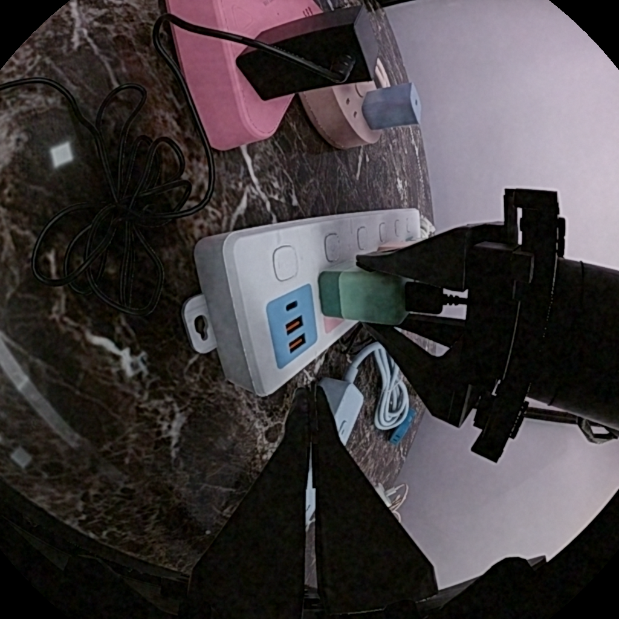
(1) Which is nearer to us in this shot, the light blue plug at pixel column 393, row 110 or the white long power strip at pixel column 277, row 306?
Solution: white long power strip
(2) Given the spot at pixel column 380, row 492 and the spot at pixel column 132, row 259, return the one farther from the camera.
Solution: spot at pixel column 380, row 492
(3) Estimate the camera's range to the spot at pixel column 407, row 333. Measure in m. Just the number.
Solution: 0.43
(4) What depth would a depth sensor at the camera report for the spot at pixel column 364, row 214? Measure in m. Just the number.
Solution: 0.19
